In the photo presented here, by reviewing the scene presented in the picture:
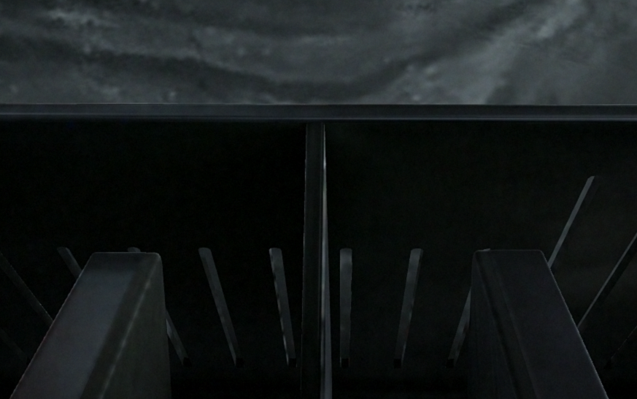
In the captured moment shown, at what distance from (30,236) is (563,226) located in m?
0.072

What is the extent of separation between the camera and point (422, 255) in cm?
14.5

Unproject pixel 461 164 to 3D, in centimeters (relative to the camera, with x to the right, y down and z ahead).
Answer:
(1.7, -0.4, 12.0)

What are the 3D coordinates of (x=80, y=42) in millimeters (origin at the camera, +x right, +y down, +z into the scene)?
(-58, -38, 248)

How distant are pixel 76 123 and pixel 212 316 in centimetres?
6.2

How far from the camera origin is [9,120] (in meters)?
0.112

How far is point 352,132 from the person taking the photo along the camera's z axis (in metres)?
0.113

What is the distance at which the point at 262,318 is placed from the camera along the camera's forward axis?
169 millimetres

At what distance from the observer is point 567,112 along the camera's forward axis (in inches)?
4.33

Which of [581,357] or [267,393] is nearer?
[581,357]

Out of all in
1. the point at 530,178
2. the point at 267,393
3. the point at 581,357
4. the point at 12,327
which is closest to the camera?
the point at 581,357

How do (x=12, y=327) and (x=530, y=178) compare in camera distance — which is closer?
(x=530, y=178)

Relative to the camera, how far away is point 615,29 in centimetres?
24.6

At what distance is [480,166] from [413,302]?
47 millimetres

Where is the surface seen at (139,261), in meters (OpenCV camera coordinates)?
(-0.017, 0.006, 0.099)

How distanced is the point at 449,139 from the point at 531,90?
13.1 cm

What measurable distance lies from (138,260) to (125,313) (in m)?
0.011

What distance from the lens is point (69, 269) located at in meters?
0.151

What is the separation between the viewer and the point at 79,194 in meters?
0.128

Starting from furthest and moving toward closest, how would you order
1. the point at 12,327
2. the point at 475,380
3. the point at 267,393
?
1. the point at 267,393
2. the point at 12,327
3. the point at 475,380

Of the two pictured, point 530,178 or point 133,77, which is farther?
point 133,77

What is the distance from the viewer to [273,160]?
0.119 meters

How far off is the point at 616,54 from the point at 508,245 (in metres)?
0.120
